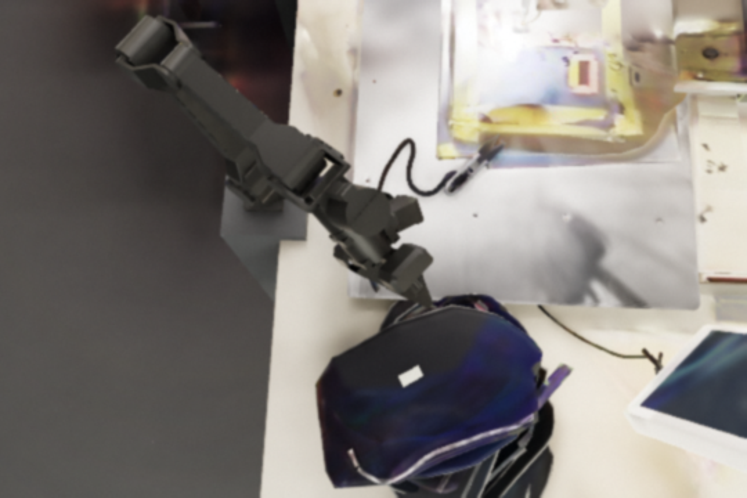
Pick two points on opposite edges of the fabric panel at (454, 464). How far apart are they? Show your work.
Real size ≈ 12.7 cm
Endpoints: (423, 477), (510, 442)
Size in the image = √((510 - 423)² + (477 - 442)²) = 94 px
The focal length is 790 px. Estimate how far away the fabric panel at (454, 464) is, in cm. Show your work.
Distance = focal length · real size / size in the image = 790 · 12.7 / 94 = 106.7 cm
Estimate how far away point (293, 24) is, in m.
1.77
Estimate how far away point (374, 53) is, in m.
1.34
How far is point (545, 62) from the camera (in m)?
1.29
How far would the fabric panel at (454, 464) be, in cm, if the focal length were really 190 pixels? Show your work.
Distance = focal length · real size / size in the image = 190 · 12.7 / 94 = 25.7 cm
